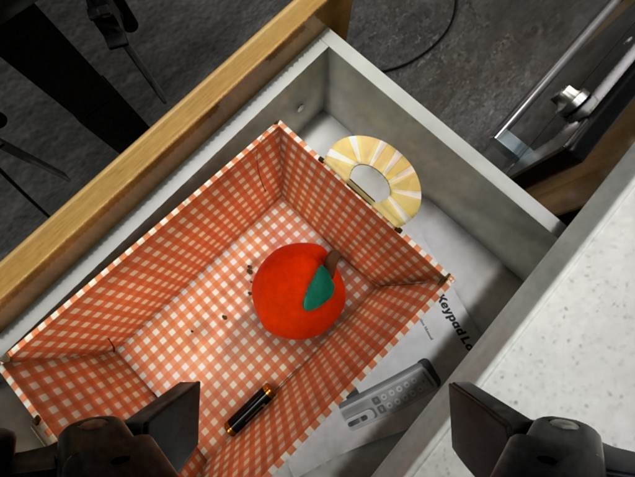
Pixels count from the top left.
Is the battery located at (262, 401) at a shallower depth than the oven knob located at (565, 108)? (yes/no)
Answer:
Yes
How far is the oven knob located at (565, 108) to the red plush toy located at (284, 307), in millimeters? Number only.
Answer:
434
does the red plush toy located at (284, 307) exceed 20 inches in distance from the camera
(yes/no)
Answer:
No
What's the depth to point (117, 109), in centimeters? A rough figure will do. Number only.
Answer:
59
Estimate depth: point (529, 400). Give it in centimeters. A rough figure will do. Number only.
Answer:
18
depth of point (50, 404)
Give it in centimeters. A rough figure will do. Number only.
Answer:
23
